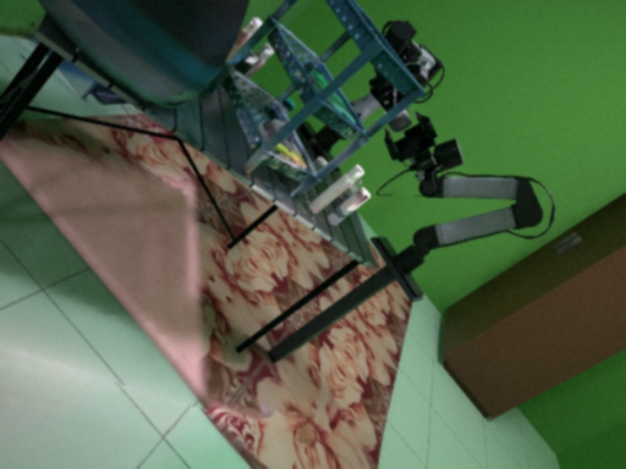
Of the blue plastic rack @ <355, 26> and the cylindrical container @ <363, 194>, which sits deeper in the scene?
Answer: the cylindrical container
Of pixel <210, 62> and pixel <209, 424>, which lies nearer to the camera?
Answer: pixel <210, 62>
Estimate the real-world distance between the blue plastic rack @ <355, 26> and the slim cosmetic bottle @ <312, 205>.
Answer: about 0.41 meters
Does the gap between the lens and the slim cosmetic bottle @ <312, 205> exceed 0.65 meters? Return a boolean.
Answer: true
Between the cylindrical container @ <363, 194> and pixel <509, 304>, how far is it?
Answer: about 1.88 meters
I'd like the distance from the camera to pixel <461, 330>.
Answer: about 2.89 meters
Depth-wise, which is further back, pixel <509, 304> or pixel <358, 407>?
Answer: pixel <509, 304>
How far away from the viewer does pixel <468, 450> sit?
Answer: about 2.36 meters
